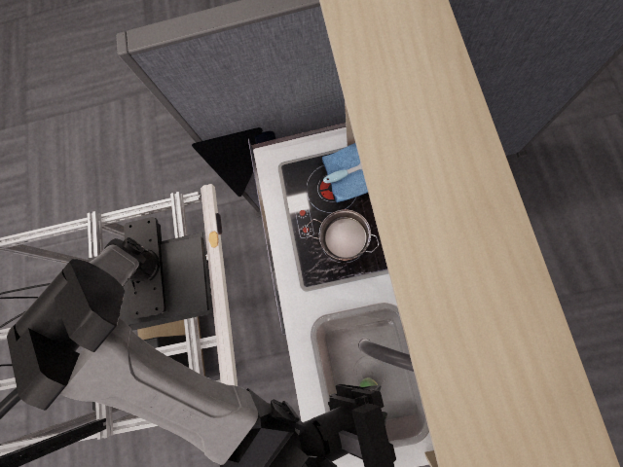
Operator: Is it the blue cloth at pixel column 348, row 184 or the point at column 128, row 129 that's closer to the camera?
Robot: the blue cloth at pixel column 348, row 184
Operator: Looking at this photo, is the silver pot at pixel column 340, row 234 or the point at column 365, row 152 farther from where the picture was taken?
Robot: the silver pot at pixel column 340, row 234
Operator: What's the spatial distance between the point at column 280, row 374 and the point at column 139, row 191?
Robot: 0.94 meters
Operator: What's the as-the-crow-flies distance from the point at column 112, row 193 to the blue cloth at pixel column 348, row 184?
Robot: 1.22 meters
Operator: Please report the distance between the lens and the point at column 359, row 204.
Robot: 0.74 meters
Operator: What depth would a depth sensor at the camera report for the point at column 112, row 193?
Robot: 1.55 meters
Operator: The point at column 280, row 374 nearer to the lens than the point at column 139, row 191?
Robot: yes
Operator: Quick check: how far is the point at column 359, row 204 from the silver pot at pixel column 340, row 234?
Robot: 0.07 meters
